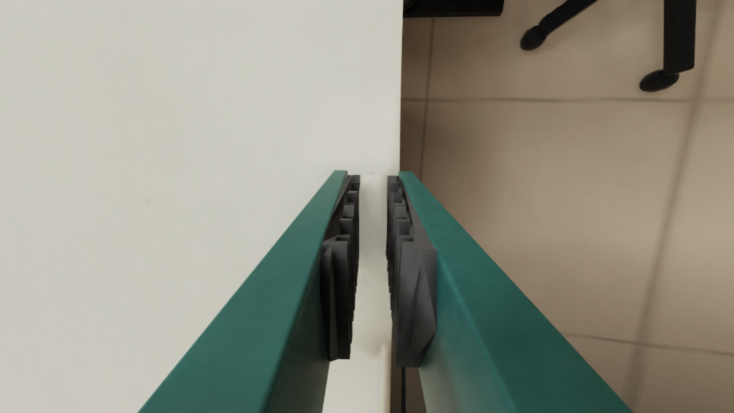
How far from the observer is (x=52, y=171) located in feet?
0.37

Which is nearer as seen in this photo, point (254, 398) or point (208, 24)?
point (254, 398)

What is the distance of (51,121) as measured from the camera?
0.11m

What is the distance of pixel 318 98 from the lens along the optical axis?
9.0 centimetres

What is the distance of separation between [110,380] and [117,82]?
143mm

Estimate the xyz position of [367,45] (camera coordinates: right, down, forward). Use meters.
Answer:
(0.000, -0.057, 0.086)

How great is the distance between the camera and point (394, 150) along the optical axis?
0.08 m

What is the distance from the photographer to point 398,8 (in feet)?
0.27

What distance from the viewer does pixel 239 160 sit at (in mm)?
98

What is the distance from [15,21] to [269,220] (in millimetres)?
142

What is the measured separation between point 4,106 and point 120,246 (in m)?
0.08

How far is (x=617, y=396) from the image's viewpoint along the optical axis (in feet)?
0.05

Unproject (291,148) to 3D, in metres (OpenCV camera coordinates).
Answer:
(-0.029, -0.022, 0.093)

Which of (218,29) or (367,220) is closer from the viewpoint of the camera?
(367,220)

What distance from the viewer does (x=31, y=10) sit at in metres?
0.10

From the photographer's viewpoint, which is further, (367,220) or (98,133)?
(98,133)

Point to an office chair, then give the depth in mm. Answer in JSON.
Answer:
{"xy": [677, 53], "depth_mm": 489}

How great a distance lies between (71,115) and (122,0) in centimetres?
5.4
